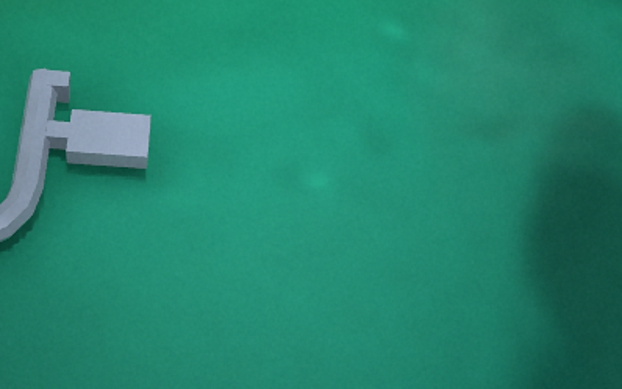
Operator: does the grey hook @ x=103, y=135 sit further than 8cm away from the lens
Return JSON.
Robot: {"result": true}
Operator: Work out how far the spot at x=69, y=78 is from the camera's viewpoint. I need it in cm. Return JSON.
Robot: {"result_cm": 17}
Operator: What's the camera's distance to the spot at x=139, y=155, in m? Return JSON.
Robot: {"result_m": 0.16}
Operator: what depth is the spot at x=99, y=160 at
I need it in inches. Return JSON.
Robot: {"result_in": 6}
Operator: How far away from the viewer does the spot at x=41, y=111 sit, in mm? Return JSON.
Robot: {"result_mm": 162}
